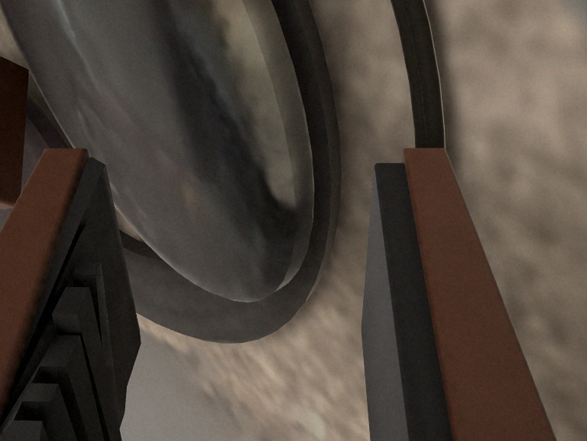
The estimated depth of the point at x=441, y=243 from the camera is 0.07 m.
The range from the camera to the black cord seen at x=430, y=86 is 0.10 m.
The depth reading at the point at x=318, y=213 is 0.12 m.
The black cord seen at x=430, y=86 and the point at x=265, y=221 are 0.03 m apart.
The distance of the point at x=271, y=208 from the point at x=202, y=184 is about 0.02 m.
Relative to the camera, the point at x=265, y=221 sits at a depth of 0.10 m.
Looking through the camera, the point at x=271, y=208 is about 0.10 m away.
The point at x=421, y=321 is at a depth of 0.06 m.
